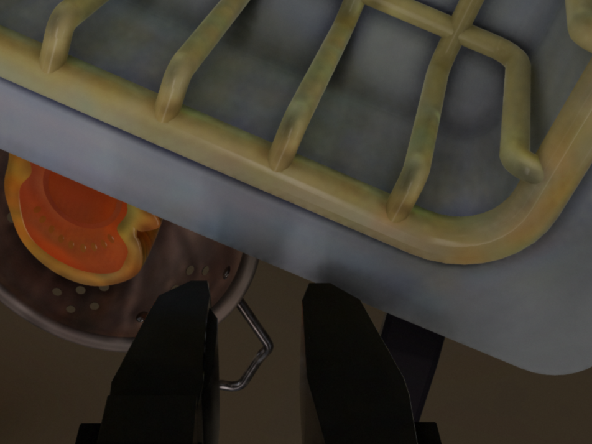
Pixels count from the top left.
### Can you see whether the spot at pixel (510,32) or the yellow basket at (13,60) is farther from the camera?
[1] the spot at pixel (510,32) [2] the yellow basket at (13,60)
1

### does the spot at pixel (219,10) sit further than 300 mm away from the lens
[1] No [2] Yes
1

### At what distance from the camera does the spot at pixel (438,189) appear?
[1] 113 mm [2] 200 mm
2

### Is the spot at pixel (213,257) nearer the camera than the spot at pixel (203,301), or is it the reverse?
[1] the spot at pixel (203,301) [2] the spot at pixel (213,257)
1

